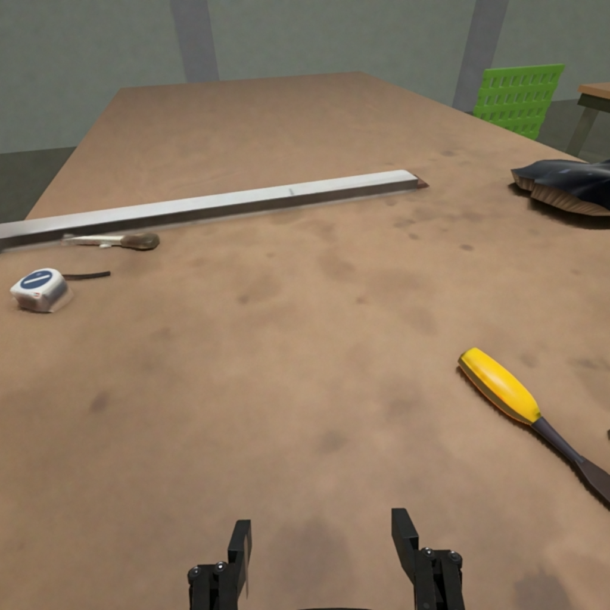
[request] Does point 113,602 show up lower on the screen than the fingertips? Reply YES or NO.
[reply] YES
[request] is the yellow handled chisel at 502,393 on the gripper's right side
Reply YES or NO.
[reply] YES
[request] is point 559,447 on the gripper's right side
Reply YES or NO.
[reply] YES
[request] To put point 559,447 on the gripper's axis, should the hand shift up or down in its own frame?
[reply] Down
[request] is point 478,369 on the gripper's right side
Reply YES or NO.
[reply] YES
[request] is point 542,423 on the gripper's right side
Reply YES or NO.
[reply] YES
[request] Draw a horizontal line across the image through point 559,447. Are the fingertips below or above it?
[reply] Below
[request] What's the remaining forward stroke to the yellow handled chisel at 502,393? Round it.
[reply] Roughly 6 inches
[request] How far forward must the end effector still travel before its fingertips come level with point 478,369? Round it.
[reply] Roughly 7 inches
